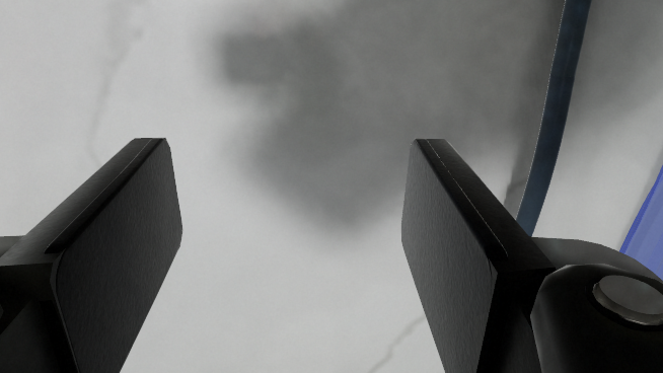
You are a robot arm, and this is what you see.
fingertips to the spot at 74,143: 15.8 cm
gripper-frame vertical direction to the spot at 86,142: Down
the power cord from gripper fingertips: 13.7 cm
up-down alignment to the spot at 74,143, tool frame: Down 3.8 cm
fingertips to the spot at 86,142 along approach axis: 11.2 cm
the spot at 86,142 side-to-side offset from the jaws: Left 9.9 cm
